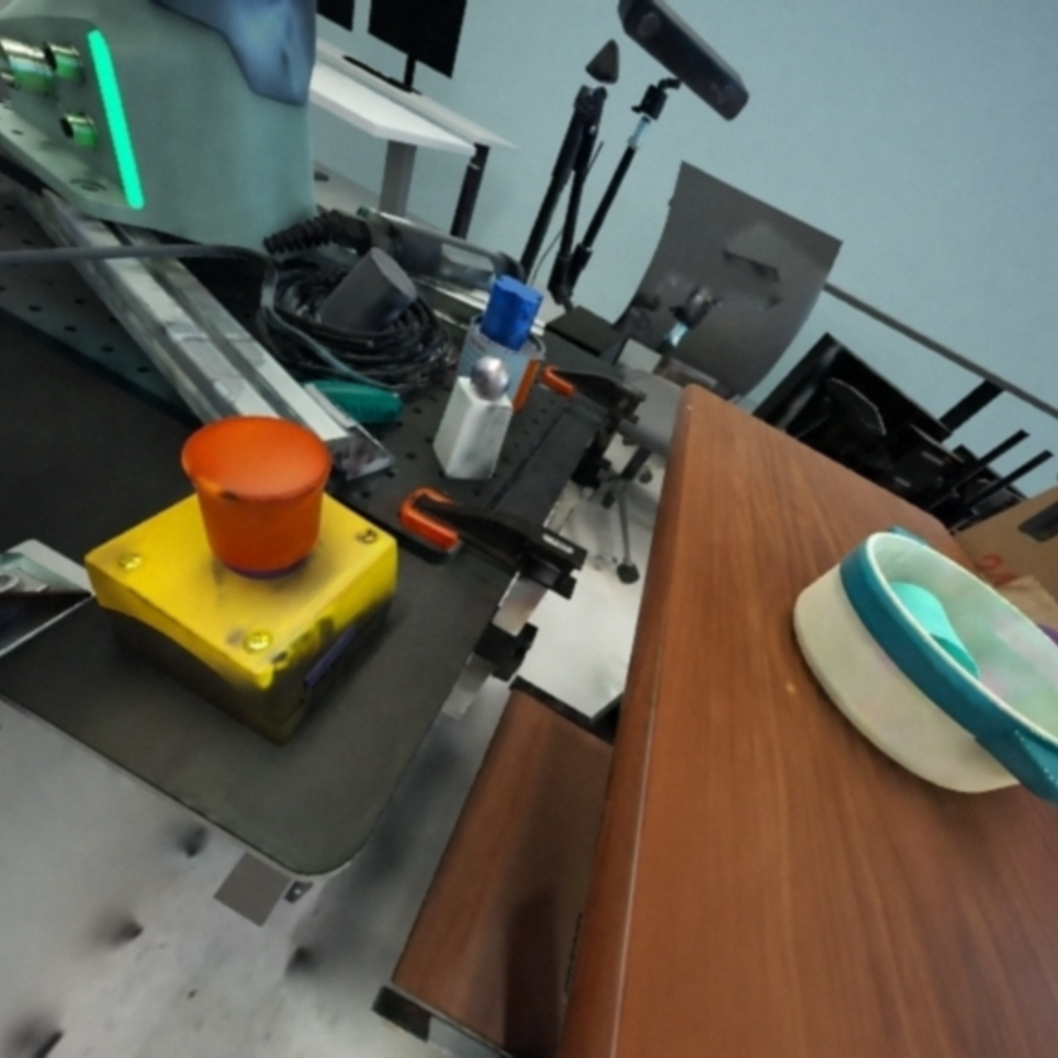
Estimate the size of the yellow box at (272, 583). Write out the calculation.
True span ≈ 8.8 cm
Edge pixels: (174, 505), (359, 652)
Span in pixels = sqrt((359 - 174)^2 + (652 - 505)^2) = 236 px
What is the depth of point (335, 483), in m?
0.239
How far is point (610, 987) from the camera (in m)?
0.118
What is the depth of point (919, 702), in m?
0.193
